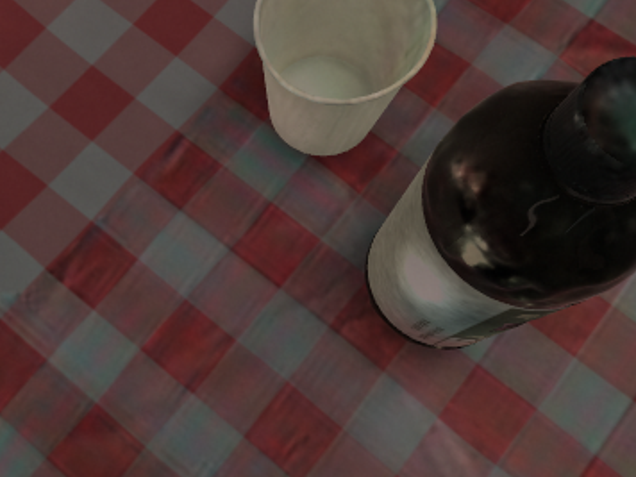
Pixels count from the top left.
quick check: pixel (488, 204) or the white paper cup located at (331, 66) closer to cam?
pixel (488, 204)
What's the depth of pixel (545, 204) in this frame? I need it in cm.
about 19.5 cm
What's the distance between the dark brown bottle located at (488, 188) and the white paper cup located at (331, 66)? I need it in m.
about 0.192 m
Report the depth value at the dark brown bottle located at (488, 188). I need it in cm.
about 20.2 cm
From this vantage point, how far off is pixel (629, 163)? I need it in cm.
about 16.8 cm
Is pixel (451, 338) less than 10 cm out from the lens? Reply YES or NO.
NO
